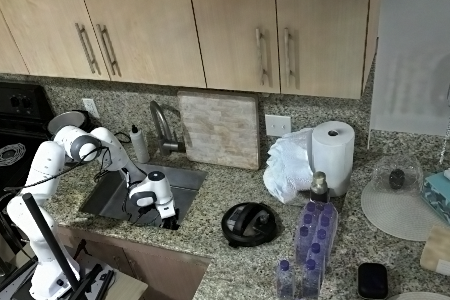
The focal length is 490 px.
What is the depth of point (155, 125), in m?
2.371
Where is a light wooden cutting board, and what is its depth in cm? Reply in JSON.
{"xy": [215, 116], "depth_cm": 219.7}
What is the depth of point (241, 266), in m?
1.921
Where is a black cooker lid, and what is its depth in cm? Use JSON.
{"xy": [239, 217], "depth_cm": 197.3}
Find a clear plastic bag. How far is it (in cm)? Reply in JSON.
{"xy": [403, 180], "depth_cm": 182.2}
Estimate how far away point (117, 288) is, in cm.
200.0
